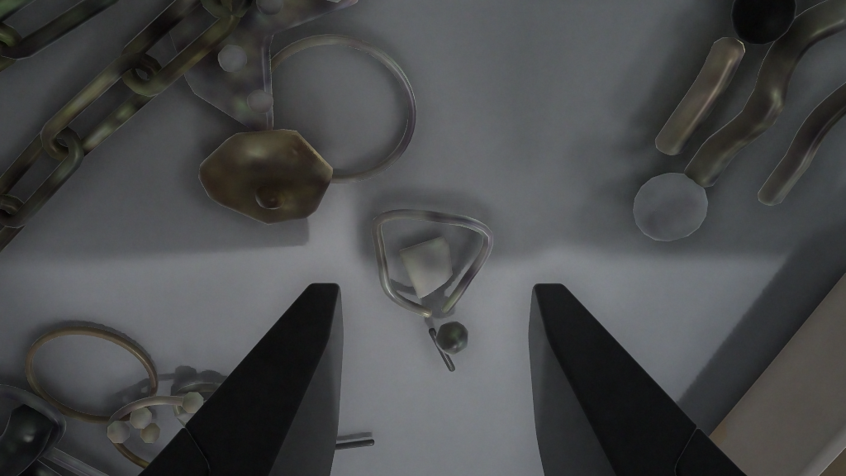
The gold earring at pixel (281,179) is roughly 0.017 m across.
Given the earring at pixel (386,280) and the bronze chain necklace at pixel (232,15), the farther one from the lens is the earring.
In the depth comparison of the thin ring at pixel (351,178) and the beaded hoop at pixel (116,434), the closer one is the thin ring.
